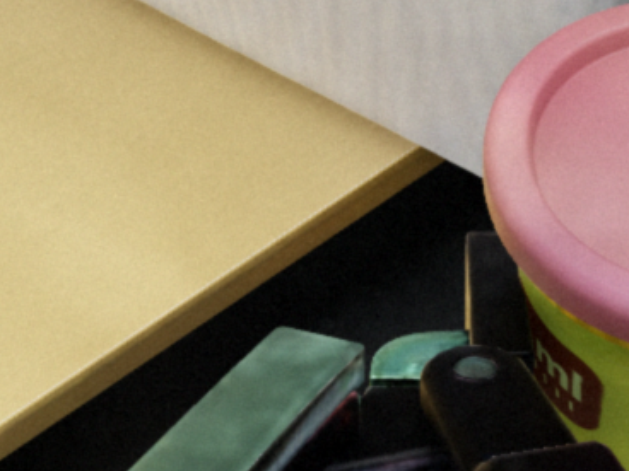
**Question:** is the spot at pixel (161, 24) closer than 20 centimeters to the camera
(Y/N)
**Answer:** N

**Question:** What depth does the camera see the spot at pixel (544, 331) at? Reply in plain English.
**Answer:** I'd estimate 14.4 centimeters.

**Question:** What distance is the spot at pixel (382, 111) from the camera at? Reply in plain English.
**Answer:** Somewhere near 35.3 centimeters.

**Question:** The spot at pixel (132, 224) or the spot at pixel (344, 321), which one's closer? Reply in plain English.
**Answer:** The spot at pixel (132, 224) is closer.

